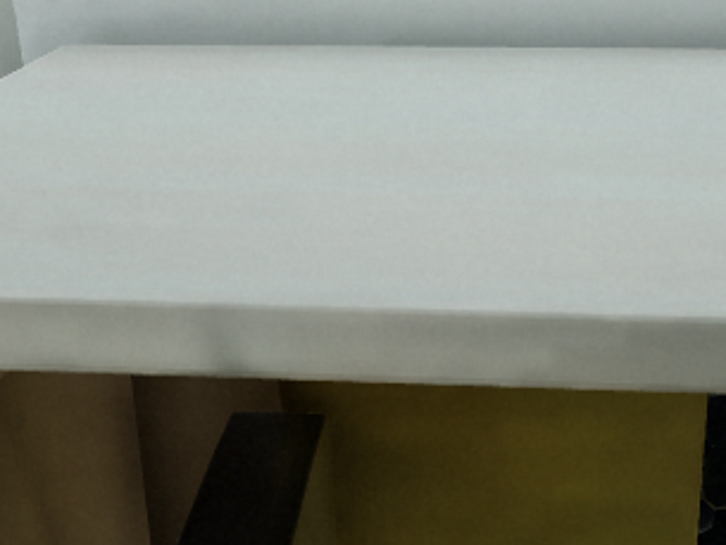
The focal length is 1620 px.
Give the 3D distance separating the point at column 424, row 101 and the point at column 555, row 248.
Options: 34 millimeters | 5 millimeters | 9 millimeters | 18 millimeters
34 millimeters
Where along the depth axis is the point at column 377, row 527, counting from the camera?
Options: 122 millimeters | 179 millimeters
122 millimeters
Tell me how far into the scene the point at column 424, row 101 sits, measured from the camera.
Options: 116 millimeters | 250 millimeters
116 millimeters
